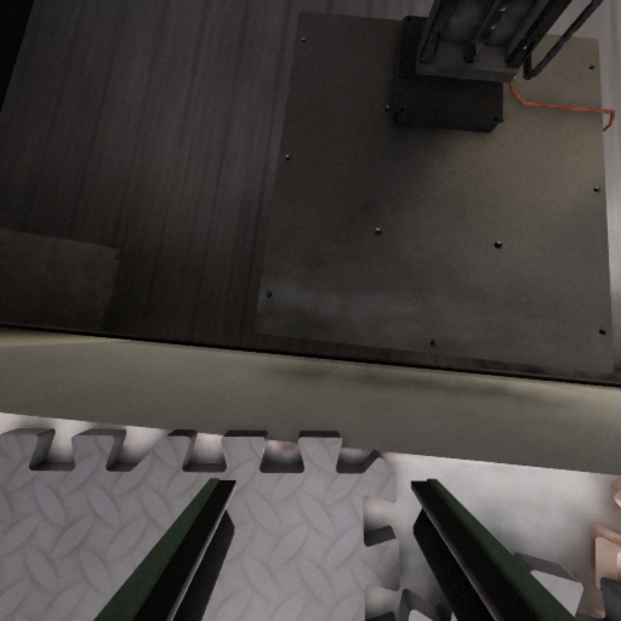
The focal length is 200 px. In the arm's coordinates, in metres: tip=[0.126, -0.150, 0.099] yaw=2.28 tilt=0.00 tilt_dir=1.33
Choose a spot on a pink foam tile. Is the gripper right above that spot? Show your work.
Pink foam tile: at (605, 533)
Where the gripper would land: (319, 457)
Offset right in the picture ≈ 0.172 m
Offset up in the picture ≈ -0.044 m
Picture right, in the arm's axes = (cos(yaw), sin(yaw)) = (cos(2.28), sin(2.28)) = (-0.651, 0.759)
Picture up, in the arm's axes = (-sin(yaw), cos(yaw)) = (-0.759, -0.651)
Move = offset right × picture right + offset up × picture up = 0.172 × (-0.651, 0.759) + (-0.044) × (-0.759, -0.651) = (-0.079, 0.159) m
Target = tip + move = (0.126, -0.150) + (-0.079, 0.159) = (0.047, 0.009) m
Length of the move = √((-0.079)² + 0.159²) = 0.178 m
Lined up (within 0.02 m)? 0.178 ≥ 0.02, so no
